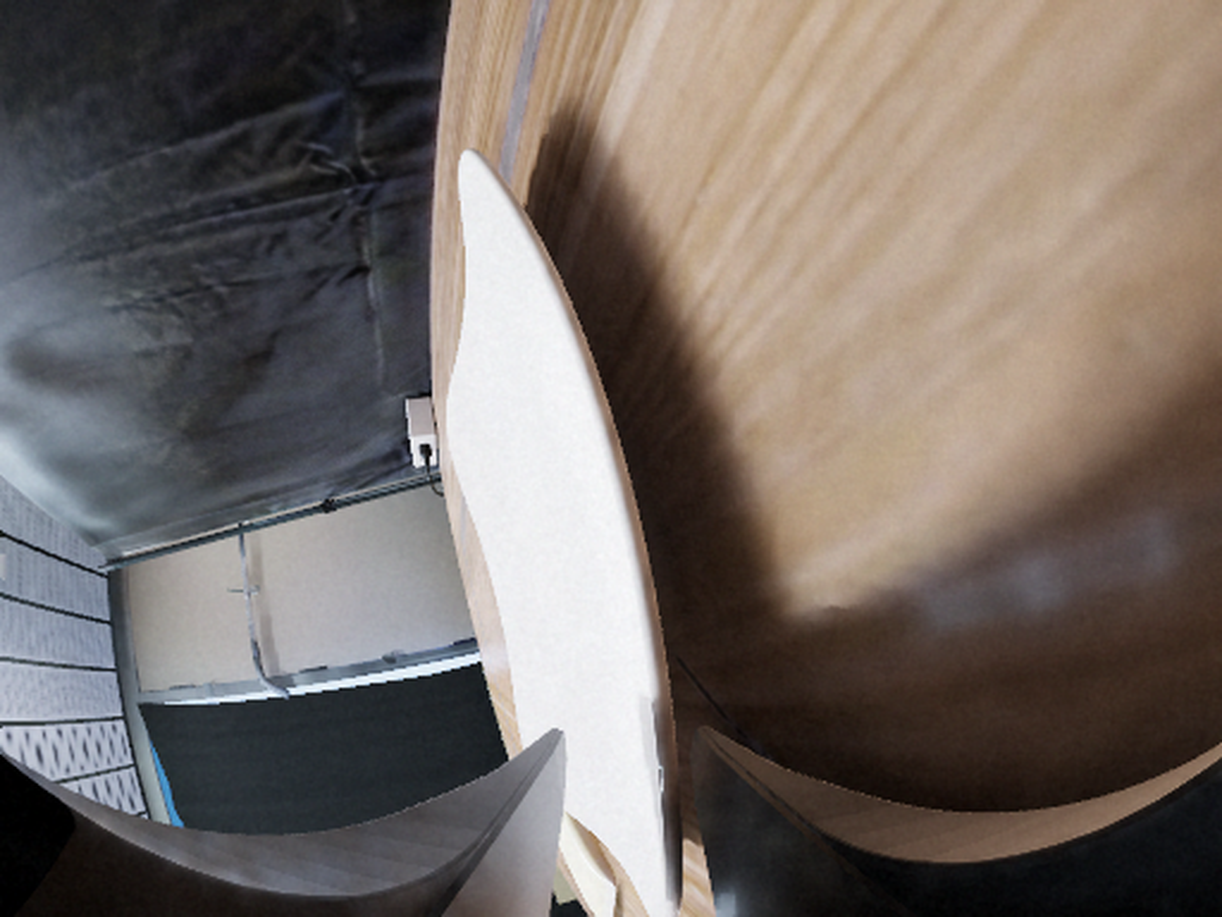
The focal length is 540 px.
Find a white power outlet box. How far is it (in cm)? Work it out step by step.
Pixel: (423, 435)
Edges: (418, 398), (432, 491)
Span in the image = √((432 - 418)² + (491 - 398)²) = 94 px
Actual span ≈ 16.0 cm
Depth = focal length · actual span / span in the image = 540 · 16.0 / 94 = 91.9 cm
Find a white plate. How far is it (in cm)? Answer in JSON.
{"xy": [583, 581], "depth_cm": 15.6}
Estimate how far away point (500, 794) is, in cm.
5.7
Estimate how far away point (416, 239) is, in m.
0.547
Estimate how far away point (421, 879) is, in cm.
2.8
